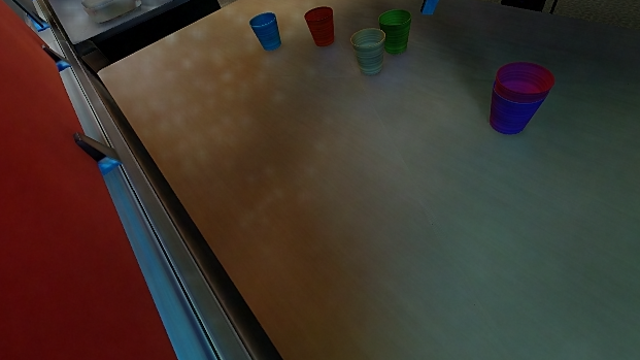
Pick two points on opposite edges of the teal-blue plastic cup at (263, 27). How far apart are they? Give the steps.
Real size ~ 10.6 cm
Endpoints: (261, 13), (268, 50)
Size in pixels = sqrt((268 - 261)**2 + (50 - 13)**2) = 38 px
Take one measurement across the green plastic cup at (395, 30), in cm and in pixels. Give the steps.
Real size ~ 10.7 cm
Endpoints: (395, 9), (395, 54)
Size in pixels = 54 - 9 = 45 px
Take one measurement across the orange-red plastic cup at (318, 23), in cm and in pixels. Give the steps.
Real size ~ 10.6 cm
Endpoints: (318, 7), (320, 46)
Size in pixels = sqrt((320 - 318)**2 + (46 - 7)**2) = 39 px
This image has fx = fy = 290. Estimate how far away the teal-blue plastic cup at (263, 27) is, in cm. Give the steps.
Depth = focal length * real size / size in pixels = 290 * 10.6 / 38 = 80.9 cm
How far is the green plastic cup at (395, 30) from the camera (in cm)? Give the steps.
Depth = focal length * real size / size in pixels = 290 * 10.7 / 45 = 69.0 cm
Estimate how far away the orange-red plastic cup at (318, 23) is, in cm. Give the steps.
Depth = focal length * real size / size in pixels = 290 * 10.6 / 39 = 78.8 cm
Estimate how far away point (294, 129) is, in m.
0.602
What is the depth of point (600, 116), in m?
0.488
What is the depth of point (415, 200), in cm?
44.6
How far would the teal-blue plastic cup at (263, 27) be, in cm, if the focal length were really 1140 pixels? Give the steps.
Depth = focal length * real size / size in pixels = 1140 * 10.6 / 38 = 318.0 cm
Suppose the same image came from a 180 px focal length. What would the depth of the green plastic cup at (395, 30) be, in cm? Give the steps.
Depth = focal length * real size / size in pixels = 180 * 10.7 / 45 = 42.8 cm
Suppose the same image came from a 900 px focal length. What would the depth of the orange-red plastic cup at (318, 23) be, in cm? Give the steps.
Depth = focal length * real size / size in pixels = 900 * 10.6 / 39 = 244.6 cm
